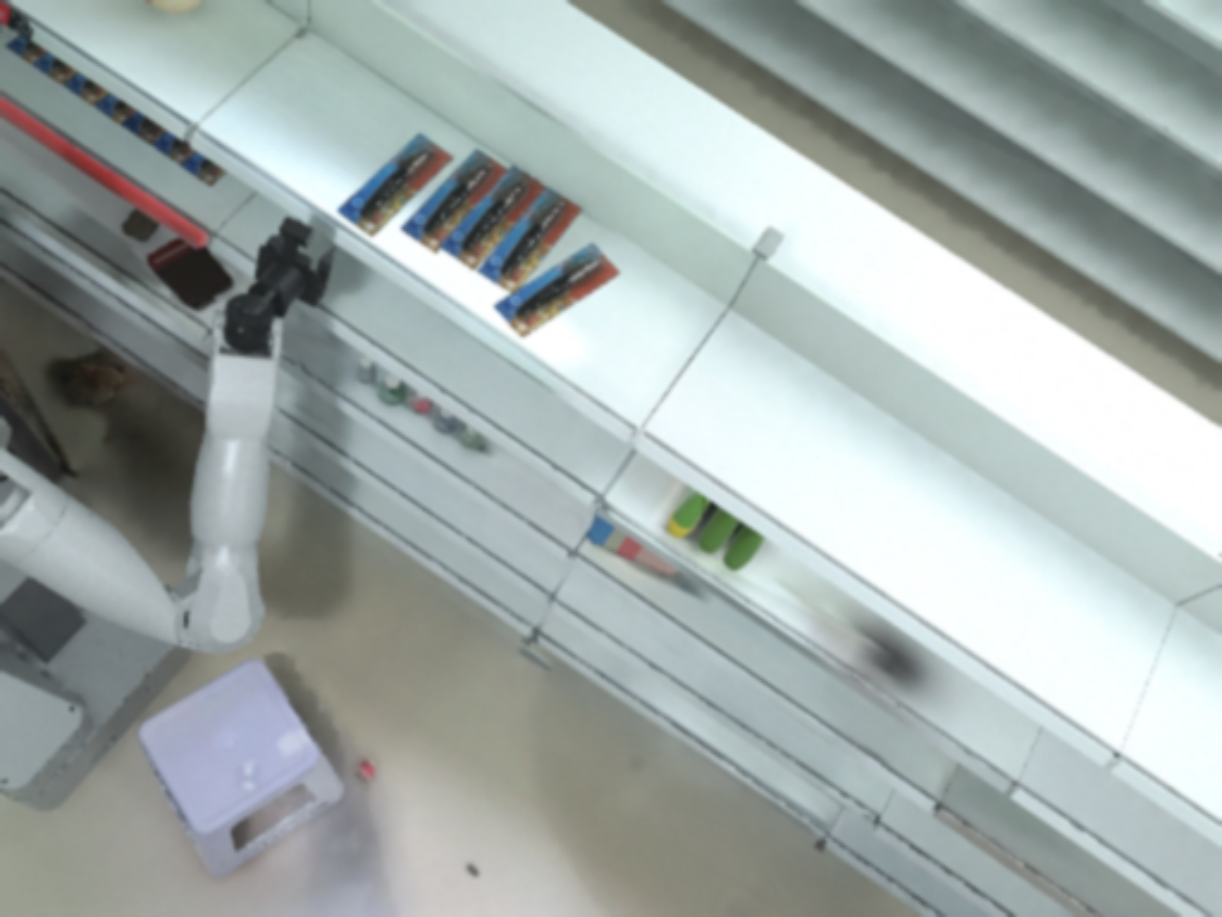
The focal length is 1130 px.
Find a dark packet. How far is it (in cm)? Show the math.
Location: (170, 261)
Opposite edges: (165, 243), (213, 298)
Size in the image = √((213 - 165)² + (298 - 243)²) = 73 px
Actual size ≈ 16.3 cm
Depth = focal length · actual size / size in the image = 1130 · 16.3 / 73 = 252.3 cm
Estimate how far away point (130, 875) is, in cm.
260.0
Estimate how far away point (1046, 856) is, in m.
2.280
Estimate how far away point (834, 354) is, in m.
1.878
